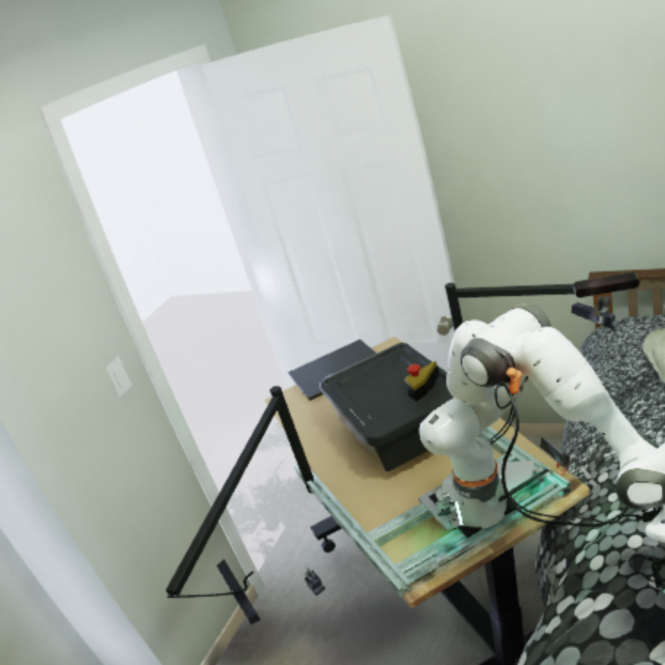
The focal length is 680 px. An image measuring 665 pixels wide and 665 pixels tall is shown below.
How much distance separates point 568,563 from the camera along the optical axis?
1.68 meters

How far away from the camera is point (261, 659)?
2.43 metres

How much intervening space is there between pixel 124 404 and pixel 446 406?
108.1 centimetres

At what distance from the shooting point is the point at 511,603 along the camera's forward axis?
185.6 cm

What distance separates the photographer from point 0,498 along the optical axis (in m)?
1.96

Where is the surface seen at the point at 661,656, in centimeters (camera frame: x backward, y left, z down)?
(-124.4, -72.6, 70.8)

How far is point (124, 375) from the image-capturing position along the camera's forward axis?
2.11 metres

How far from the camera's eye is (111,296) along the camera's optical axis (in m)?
2.07

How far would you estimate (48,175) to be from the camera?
1.83 m

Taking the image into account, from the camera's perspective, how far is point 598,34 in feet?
6.99

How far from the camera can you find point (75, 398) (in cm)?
192.0

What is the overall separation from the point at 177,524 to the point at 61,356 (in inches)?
31.33

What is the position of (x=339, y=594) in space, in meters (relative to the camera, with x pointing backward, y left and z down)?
(-2.648, -0.034, 1.080)

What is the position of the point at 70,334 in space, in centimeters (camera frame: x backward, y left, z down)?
(-191.3, 78.1, 0.8)
